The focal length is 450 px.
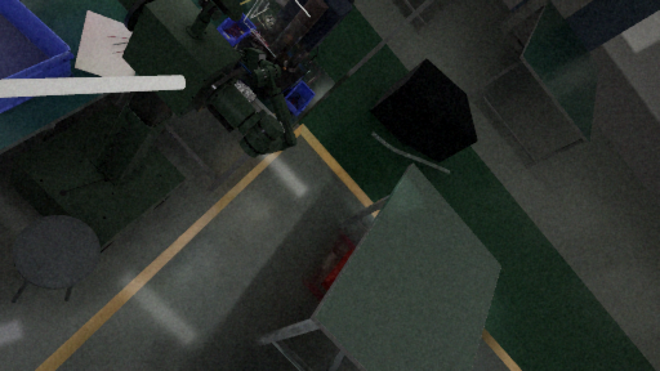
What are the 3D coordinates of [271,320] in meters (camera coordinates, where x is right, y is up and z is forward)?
(-0.364, -0.837, 2.792)

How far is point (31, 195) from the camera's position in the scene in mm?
2122

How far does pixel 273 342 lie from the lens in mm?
2564

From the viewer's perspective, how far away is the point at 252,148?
163.4cm

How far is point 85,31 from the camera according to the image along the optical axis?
6.262 feet

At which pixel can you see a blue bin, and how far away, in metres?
(303, 93), 2.539 metres

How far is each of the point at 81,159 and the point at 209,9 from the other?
1.186 m

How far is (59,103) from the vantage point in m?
1.727

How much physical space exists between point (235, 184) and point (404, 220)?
1.157 metres

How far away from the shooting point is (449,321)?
2.558 metres

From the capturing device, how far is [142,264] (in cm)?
246.1

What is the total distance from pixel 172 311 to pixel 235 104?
1.409m

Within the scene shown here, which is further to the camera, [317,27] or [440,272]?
[440,272]

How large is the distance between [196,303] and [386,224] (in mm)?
1167

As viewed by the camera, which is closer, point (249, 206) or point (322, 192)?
point (249, 206)

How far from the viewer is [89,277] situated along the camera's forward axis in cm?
228.1

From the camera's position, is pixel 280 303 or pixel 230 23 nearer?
pixel 230 23

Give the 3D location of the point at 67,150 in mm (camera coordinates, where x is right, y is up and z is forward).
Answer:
(-1255, 170, 2150)
